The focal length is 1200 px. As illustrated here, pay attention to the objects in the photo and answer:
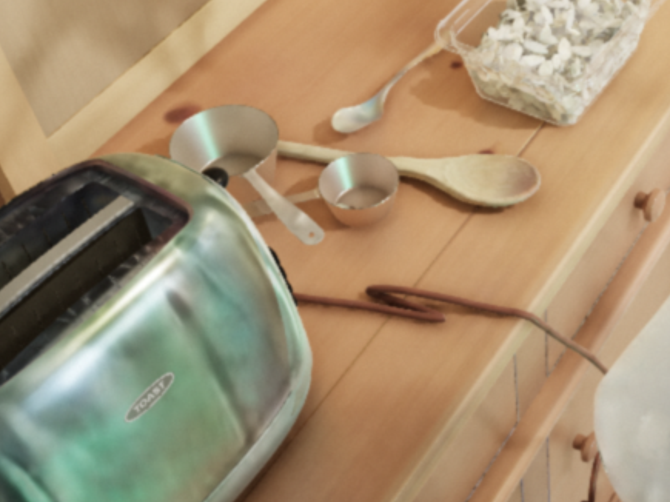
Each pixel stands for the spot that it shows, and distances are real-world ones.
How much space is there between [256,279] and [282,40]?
42.3cm

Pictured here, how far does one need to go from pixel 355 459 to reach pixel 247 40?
46.1 cm

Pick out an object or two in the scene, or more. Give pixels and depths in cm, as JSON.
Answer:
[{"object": "clear plastic container", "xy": [453, 33], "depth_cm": 96.1}, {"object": "silver toaster", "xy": [60, 391], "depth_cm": 62.2}]

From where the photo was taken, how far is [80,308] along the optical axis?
0.644m

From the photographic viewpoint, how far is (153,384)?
26.01 inches

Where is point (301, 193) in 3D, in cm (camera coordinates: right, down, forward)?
(-2.4, -4.3, 90.7)

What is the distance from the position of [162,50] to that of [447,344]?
1.260 ft

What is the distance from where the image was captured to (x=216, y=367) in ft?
2.279

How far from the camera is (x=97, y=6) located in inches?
38.20

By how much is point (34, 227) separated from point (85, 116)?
0.290 metres

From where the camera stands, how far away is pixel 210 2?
106.6 centimetres

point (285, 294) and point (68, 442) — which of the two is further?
point (285, 294)

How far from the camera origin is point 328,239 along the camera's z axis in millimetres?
909

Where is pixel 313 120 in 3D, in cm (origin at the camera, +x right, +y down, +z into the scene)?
(-1.7, -10.8, 100.5)

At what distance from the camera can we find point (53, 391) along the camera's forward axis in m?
0.620

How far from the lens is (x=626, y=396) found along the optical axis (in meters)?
0.446
